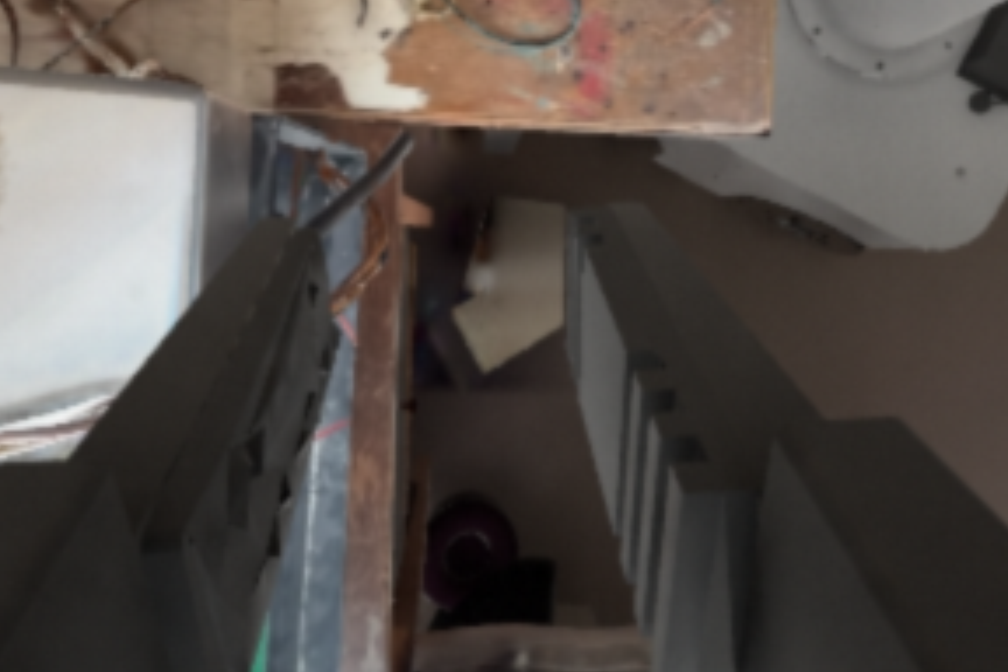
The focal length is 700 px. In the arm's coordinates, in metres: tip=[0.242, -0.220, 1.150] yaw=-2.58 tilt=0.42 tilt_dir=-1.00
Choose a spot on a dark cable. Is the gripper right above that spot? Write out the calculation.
Dark cable: pixel (397, 148)
Spot straight below the gripper: (468, 233)
Gap right in the image ≈ -0.026 m
Gap up in the image ≈ 0.039 m
Image right, in the arm's axes = (cos(yaw), sin(yaw)) = (cos(-2.58), sin(-2.58)) = (-0.846, -0.533)
Image up, in the arm's axes = (-sin(yaw), cos(yaw)) = (0.533, -0.846)
Move = gap right · image right + gap up · image up = -0.026 · (-0.846, -0.533) + 0.039 · (0.533, -0.846) = (0.043, -0.019) m
Goal = tip + move = (0.242, -0.220) + (0.043, -0.019) = (0.285, -0.239) m
Length of the move = √(0.043² + (-0.019)²) = 0.047 m
Lined up (within 0.02 m)? 0.047 ≥ 0.02, so no
